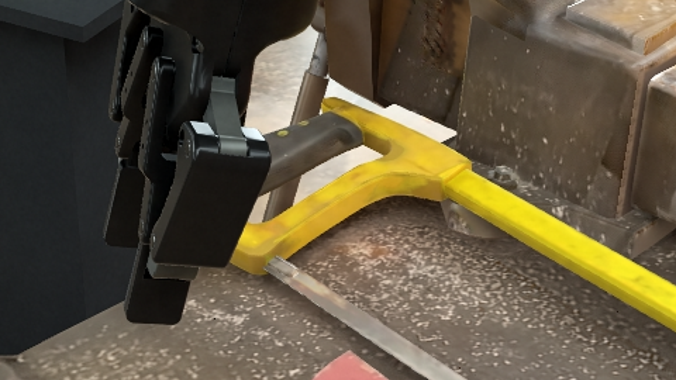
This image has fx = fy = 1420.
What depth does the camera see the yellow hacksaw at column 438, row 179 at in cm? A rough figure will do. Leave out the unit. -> 77
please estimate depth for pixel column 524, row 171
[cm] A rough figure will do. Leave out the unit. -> 79
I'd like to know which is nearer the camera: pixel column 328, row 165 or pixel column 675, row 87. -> pixel column 675, row 87
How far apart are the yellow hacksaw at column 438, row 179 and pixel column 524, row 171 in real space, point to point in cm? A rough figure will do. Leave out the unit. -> 5
